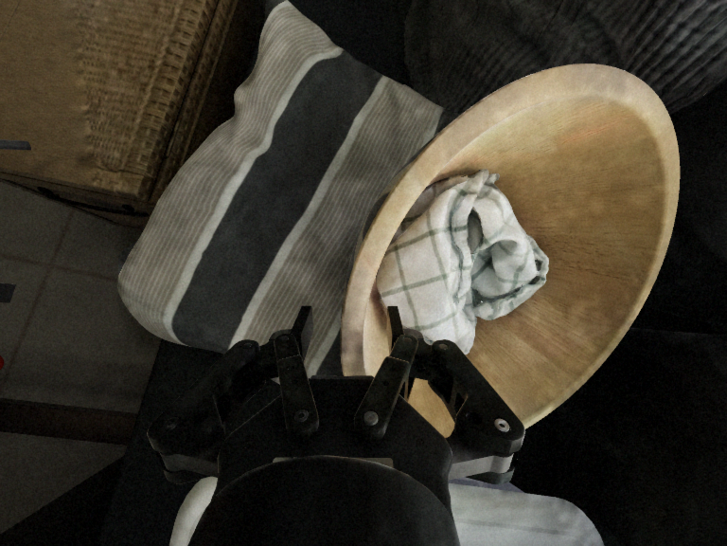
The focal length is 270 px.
how far is pixel <41, 66> from pixel <544, 190> in real life
Around 33.4 in, point to point.

Which has the lower depth value, pixel <1, 194> or pixel <41, 66>?
It's pixel <41, 66>.

For this image, determine the depth of pixel <601, 448>.
That's 11.8 in.

I'm trying to figure out if pixel <646, 161> or pixel <17, 382> is closer to the camera. Which?
Closer: pixel <646, 161>

What's the z-distance of pixel <576, 309> from the camera?
It's roughly 11.6 in from the lens.

